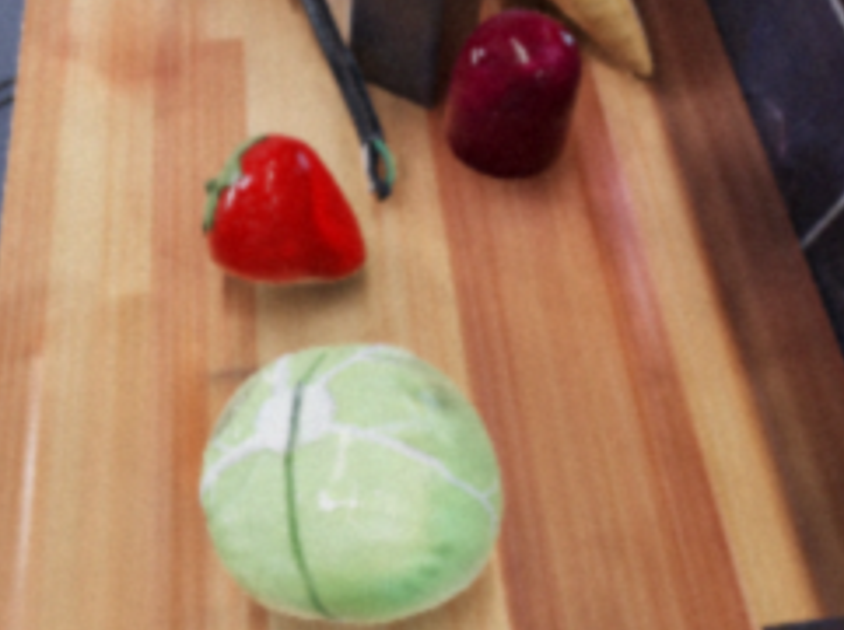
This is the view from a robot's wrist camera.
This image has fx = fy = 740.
Q: Tell me how far into the scene the dark red dome at pixel (530, 92) sits, measured from the camera. In millimeters, please.
A: 207
Q: Does the dark red dome at pixel (530, 92) surpass 28 millimeters in width? (Y/N)
A: Y
Q: From this vantage point, how far off is the green cabbage at pixel (369, 432) (millimeters)?
A: 135
